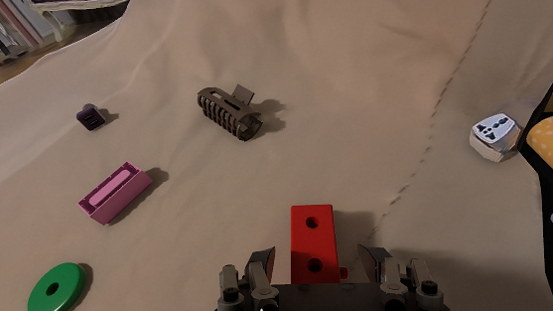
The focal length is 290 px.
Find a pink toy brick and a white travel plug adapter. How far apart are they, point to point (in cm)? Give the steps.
Pink toy brick: at (104, 199), depth ≈ 29.9 cm
White travel plug adapter: at (496, 128), depth ≈ 32.2 cm
Difference in the image plane ≈ 42.1 cm
Depth difference = 32.2 - 29.9 = 2.3 cm
Total distance = √(difference in the image plane² + depth difference²) = √(42.1² + 2.3²) = 42.2 cm
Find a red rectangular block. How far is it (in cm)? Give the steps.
Position in the image: (320, 241)
Opposite edges: (290, 243), (336, 243)
Apparent size = 336 - 290 = 46 px
Actual size ≈ 3.4 cm
Depth = focal length × actual size / apparent size = 290 × 3.4 / 46 = 21.4 cm
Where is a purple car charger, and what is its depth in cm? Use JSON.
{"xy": [91, 118], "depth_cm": 41.5}
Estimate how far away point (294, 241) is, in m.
0.223
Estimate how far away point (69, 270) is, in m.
0.268
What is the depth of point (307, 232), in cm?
22.8
